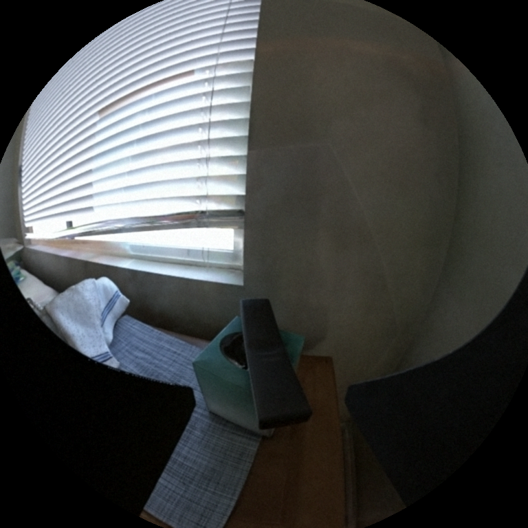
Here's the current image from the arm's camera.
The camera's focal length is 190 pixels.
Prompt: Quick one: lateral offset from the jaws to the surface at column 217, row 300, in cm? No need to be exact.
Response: left by 12

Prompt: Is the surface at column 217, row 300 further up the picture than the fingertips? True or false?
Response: true

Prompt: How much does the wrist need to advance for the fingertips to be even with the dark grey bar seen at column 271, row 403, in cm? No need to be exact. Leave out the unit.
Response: 6

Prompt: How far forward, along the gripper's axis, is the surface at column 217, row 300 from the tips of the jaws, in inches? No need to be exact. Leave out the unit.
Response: 15

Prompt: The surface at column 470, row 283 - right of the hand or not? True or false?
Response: true

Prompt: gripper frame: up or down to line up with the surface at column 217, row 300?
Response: down

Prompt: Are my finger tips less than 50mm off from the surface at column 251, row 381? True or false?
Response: false

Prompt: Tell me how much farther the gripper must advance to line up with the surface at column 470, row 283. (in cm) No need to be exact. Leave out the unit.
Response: 16

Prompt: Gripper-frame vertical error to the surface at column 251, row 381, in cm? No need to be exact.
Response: down by 6

